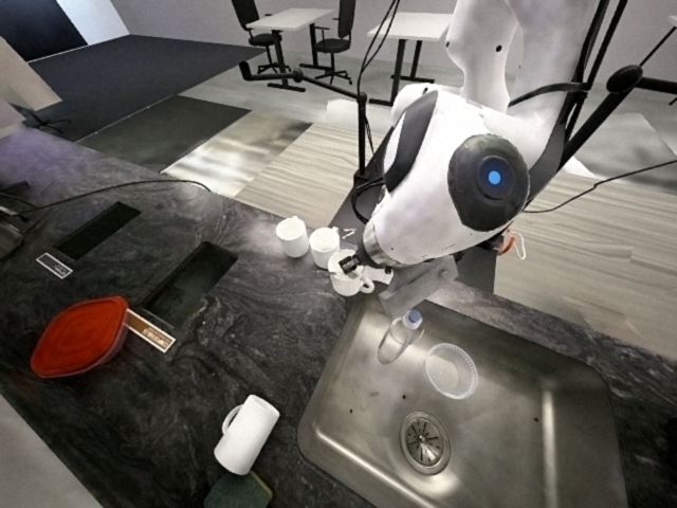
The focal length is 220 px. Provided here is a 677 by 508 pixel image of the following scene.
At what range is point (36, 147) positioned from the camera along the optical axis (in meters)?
1.05

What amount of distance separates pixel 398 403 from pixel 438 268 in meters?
0.42

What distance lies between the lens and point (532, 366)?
21.72 inches

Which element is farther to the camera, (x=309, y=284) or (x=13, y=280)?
(x=13, y=280)

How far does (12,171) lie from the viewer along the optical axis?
0.94m

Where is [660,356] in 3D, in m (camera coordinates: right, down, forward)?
(0.675, 0.214, 0.456)

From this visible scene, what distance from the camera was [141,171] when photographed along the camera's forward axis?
2.955ft

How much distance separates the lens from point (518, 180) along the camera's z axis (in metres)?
0.16

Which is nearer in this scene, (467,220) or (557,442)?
(467,220)

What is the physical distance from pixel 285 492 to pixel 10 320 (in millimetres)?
807

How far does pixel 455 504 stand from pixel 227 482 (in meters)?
0.45

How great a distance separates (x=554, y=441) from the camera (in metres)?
0.48

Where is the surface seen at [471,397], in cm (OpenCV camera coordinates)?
(33.3, 36.0, 54.6)

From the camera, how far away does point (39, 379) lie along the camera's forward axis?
433mm

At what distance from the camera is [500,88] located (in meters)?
0.41

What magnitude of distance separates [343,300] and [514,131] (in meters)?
0.44
